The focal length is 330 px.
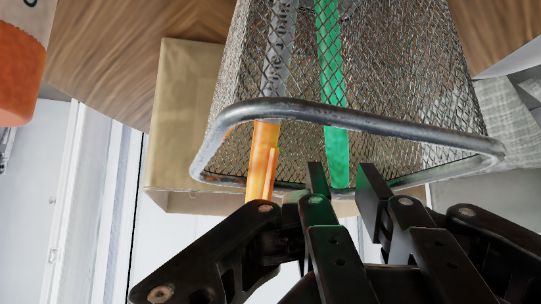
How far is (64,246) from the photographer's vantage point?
168.4 cm

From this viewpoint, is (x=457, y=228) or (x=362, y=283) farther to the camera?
(x=457, y=228)

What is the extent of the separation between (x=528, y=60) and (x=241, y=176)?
2.549 ft

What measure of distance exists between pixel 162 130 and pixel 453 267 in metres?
0.181

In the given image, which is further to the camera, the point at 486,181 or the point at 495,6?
the point at 486,181

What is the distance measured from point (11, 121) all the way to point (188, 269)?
0.074m

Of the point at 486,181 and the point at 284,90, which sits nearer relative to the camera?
the point at 284,90

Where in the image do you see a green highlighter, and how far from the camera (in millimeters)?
(338, 154), 173 millimeters

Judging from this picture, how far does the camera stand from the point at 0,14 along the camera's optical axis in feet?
0.309

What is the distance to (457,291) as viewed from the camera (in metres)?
0.076

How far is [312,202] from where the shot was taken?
0.121m

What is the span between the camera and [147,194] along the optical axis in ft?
0.759

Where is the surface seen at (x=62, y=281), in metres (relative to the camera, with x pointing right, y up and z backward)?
(-1.058, -0.657, -1.665)

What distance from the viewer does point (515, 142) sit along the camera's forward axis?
128.5cm

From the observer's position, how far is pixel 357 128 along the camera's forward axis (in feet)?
0.293

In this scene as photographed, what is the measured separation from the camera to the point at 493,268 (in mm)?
114

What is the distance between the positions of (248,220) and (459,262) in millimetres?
60

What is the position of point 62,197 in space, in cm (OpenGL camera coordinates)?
(-110.0, -23.9, -173.7)
